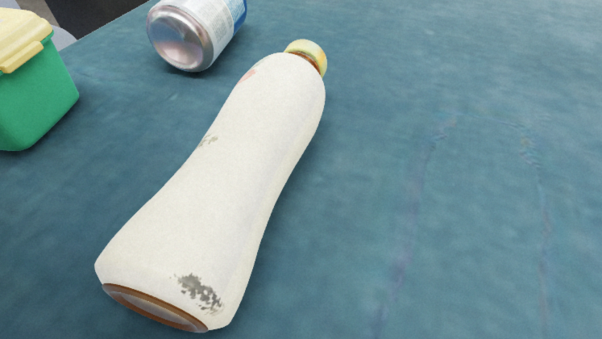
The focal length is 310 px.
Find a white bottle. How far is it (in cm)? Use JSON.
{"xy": [183, 252], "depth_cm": 12.3}
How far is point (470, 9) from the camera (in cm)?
44.8
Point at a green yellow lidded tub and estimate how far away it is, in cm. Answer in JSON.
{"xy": [5, 53], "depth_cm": 20.2}
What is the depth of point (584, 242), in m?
0.207
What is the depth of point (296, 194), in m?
0.222
